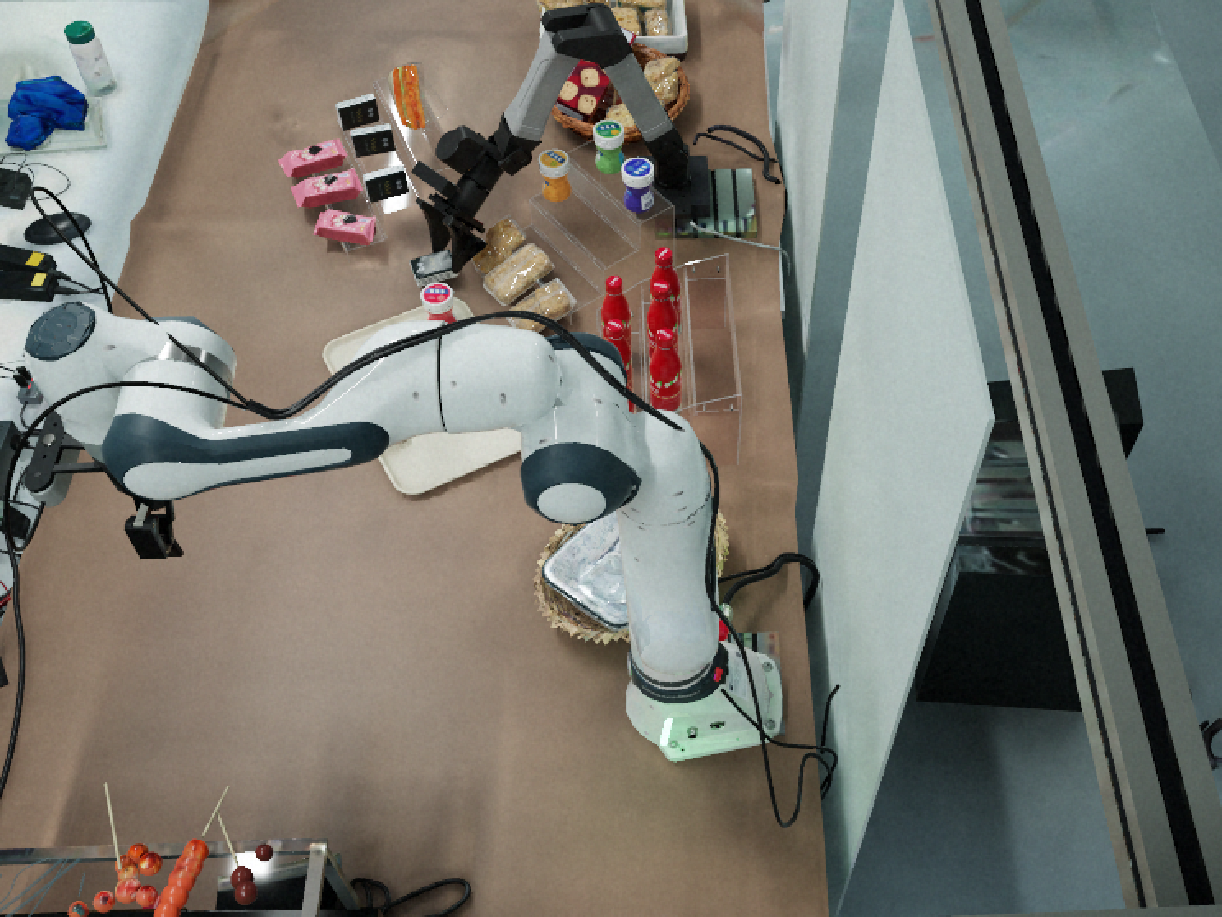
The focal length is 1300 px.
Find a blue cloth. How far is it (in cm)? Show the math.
Position in the image: (45, 105)
Endpoints: (8, 112), (86, 112)
Size in the image = 86 - 8 = 78 px
Real size ≈ 14.8 cm
Depth = focal length × real size / size in the image = 1300 × 14.8 / 78 = 246.7 cm
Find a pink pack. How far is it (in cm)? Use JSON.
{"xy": [350, 229], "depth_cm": 235.2}
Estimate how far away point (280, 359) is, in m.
2.250
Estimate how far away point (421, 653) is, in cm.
191.7
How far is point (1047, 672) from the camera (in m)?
2.571
